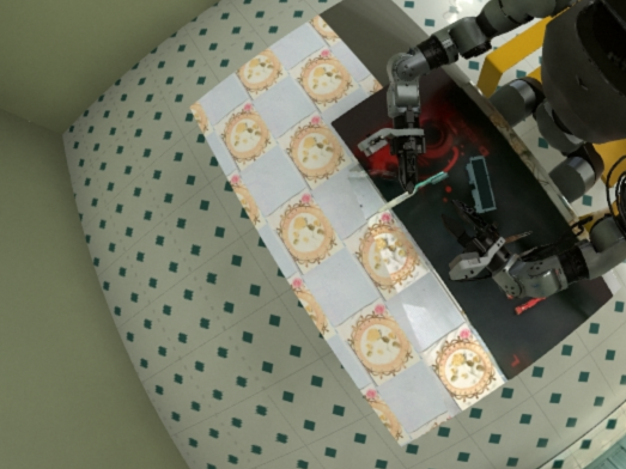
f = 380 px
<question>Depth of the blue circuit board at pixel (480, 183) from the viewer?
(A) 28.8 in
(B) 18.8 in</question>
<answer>A</answer>
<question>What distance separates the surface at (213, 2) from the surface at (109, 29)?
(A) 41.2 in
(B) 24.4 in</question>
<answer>B</answer>
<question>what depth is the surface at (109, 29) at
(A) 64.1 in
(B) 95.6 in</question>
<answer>A</answer>
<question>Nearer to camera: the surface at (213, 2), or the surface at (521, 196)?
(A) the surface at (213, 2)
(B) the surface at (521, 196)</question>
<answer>B</answer>
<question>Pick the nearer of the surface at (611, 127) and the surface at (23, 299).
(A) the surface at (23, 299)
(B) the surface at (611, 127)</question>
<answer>B</answer>
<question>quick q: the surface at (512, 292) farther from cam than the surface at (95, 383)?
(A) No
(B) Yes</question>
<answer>A</answer>
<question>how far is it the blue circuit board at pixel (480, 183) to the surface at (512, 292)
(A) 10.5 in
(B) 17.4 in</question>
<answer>A</answer>
